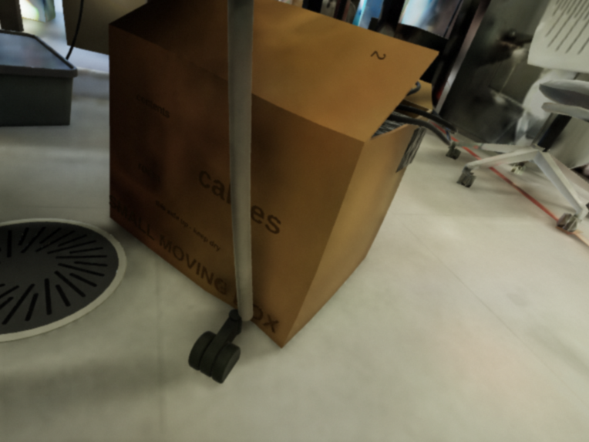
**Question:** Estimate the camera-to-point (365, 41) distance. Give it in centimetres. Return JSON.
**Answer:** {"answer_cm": 38.2}

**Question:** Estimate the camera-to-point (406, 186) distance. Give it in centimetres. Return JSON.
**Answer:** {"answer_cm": 111.9}

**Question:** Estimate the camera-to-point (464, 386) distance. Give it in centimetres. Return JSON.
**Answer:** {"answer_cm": 48.3}

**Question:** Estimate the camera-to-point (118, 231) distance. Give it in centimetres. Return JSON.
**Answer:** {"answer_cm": 58.0}

